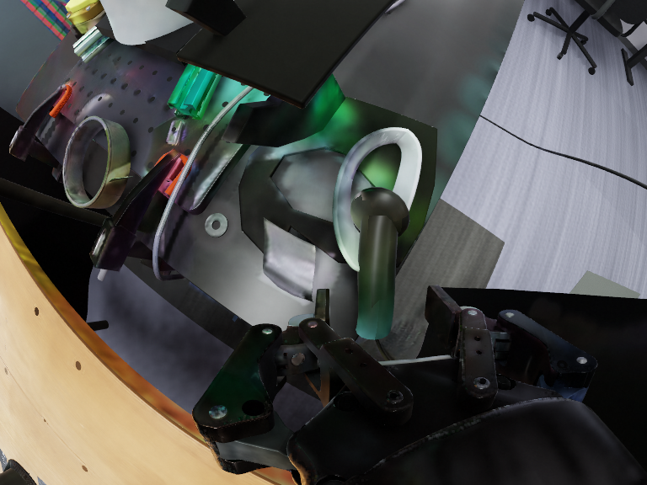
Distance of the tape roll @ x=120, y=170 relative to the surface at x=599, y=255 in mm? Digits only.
1842
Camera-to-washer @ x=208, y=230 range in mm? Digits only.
210
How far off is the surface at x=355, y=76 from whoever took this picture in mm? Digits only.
231
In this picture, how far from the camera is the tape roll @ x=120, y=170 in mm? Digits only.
197
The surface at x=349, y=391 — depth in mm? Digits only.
84
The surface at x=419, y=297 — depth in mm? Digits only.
1035
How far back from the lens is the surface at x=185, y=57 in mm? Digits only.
78
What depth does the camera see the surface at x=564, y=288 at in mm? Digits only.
1033
